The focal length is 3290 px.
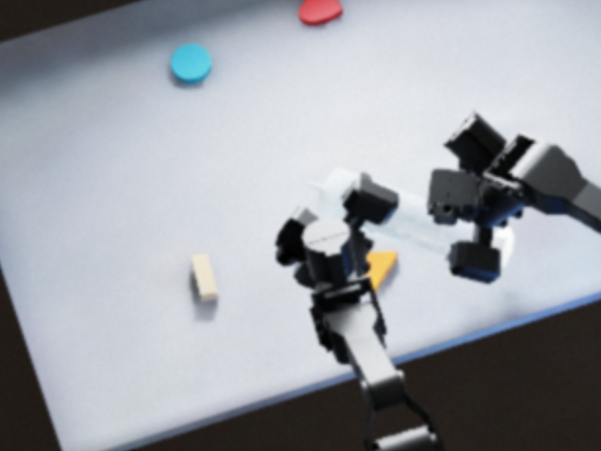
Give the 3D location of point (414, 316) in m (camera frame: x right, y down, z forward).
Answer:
(0.148, 0.118, 4.270)

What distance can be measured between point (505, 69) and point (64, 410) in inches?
29.71

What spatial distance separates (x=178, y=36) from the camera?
445.7 centimetres

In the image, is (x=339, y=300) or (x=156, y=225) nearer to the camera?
(x=339, y=300)

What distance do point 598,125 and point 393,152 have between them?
0.902ft

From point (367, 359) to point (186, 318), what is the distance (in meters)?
0.480

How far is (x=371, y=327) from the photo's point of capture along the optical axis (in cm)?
393.1

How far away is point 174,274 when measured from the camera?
4309mm

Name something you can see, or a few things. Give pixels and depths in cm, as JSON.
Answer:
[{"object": "red heart block", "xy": [328, 8], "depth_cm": 444.9}]

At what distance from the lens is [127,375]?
4.252 meters

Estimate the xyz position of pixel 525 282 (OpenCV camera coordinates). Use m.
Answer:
(0.292, 0.074, 4.284)

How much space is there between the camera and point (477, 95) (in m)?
4.401

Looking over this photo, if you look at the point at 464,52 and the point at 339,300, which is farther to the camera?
the point at 464,52

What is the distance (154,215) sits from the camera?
434.6 cm

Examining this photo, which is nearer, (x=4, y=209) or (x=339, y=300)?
(x=339, y=300)

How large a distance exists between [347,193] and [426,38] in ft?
1.488

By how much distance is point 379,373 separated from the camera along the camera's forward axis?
3821 mm

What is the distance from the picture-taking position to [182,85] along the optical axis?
4425 millimetres
